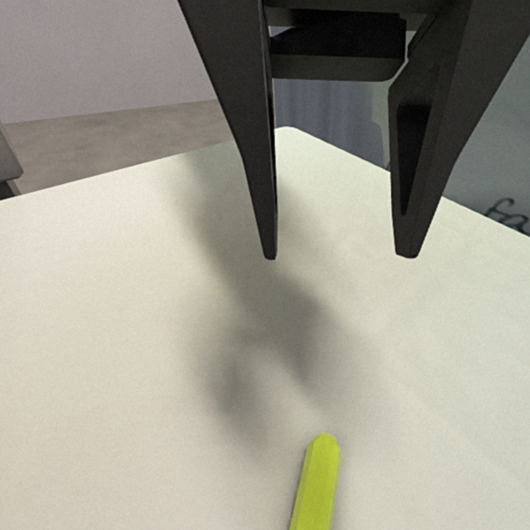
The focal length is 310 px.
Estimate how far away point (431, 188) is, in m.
0.094
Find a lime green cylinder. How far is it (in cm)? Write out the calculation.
Pixel: (317, 478)
Opposite edges: (296, 497), (334, 502)
Span in the image = sqrt((334 - 296)**2 + (502 - 497)**2) = 38 px
Actual span ~ 1.9 cm
Depth = focal length * actual span / span in the image = 310 * 1.9 / 38 = 15.5 cm
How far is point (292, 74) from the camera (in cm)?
13.0
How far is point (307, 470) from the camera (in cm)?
16.2
